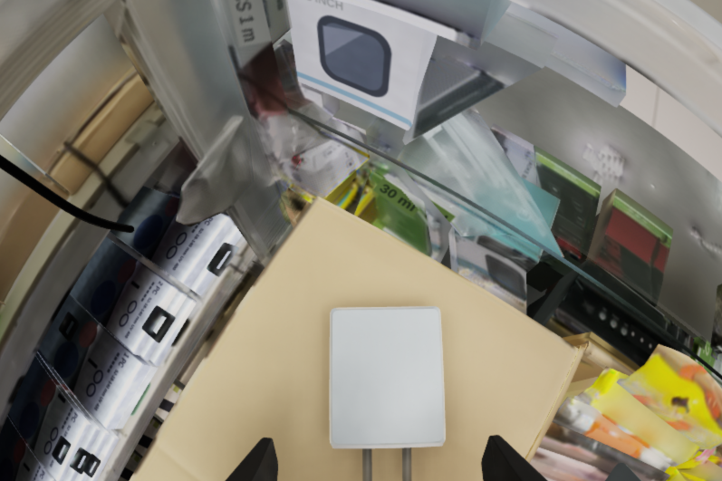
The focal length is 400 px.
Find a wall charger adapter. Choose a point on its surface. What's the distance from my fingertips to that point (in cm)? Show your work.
Where the fingertips would meet: at (381, 452), depth ≈ 11.5 cm
Wall charger adapter: at (400, 362), depth ≈ 15.8 cm
Ahead = object depth - fingertip depth = 15.8 - 11.5 = 4.3 cm
Right of the fingertips ≈ 1.0 cm
Down from the fingertips ≈ -2.1 cm
Total distance = sqrt(ahead^2 + right^2 + down^2) = sqrt(4.3^2 + 1.0^2 + (-2.1)^2) = 4.9 cm
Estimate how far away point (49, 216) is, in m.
0.239
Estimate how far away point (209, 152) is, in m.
0.215
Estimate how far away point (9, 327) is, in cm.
22.0
